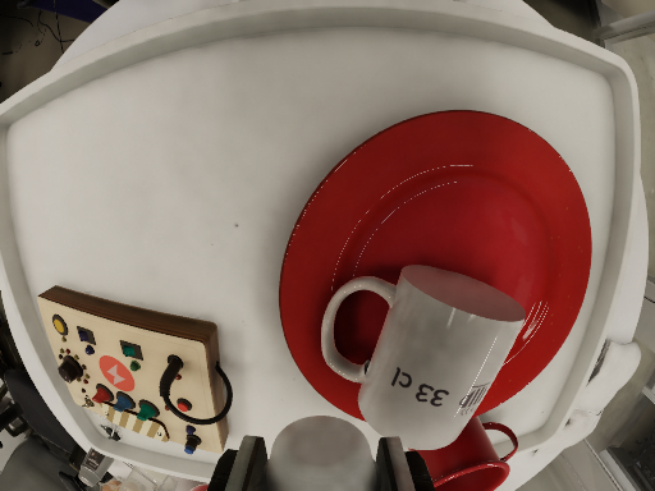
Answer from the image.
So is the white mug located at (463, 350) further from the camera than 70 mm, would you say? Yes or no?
yes
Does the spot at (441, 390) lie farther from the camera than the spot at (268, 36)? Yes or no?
no
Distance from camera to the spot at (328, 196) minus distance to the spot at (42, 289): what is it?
-43 mm
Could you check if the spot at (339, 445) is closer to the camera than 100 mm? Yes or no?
yes
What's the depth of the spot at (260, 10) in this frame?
134 mm
